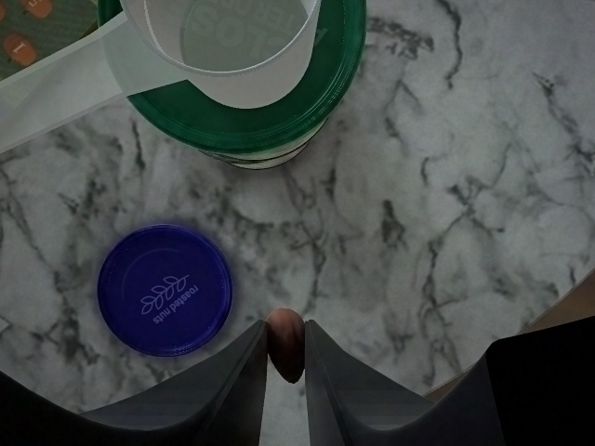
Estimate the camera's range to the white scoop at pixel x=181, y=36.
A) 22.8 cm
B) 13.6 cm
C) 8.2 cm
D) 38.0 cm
B
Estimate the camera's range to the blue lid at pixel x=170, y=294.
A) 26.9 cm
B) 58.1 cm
A
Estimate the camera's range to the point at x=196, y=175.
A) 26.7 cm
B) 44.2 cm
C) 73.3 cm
A
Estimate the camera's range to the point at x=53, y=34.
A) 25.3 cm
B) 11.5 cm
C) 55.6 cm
A
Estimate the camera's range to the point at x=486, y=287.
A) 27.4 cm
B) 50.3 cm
A
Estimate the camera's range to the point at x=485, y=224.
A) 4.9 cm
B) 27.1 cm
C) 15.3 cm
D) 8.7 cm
B
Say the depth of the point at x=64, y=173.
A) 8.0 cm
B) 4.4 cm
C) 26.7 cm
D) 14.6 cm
C
